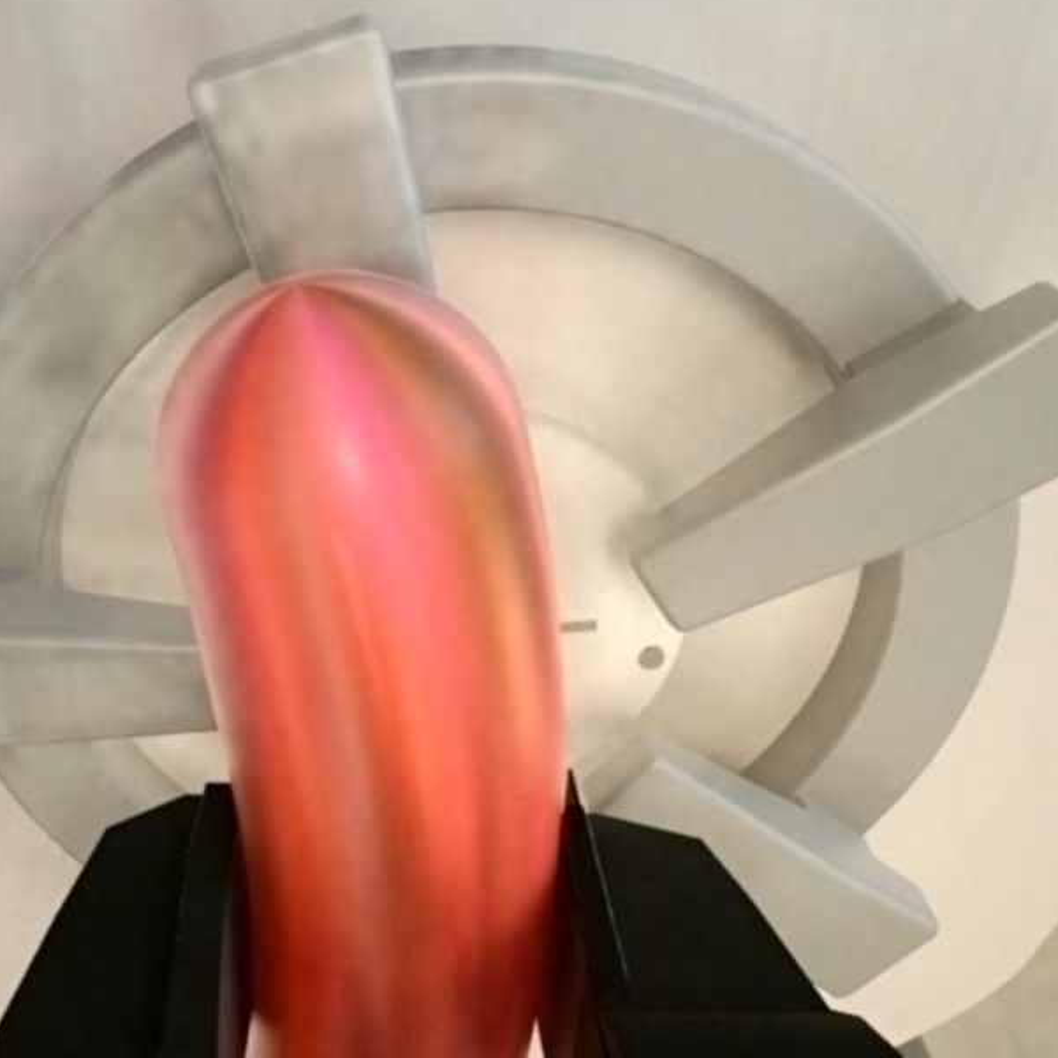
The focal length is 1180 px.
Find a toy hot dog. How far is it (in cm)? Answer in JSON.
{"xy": [360, 629], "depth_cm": 7.2}
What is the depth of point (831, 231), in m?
0.119
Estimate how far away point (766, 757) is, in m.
0.163
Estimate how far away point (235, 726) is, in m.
0.082
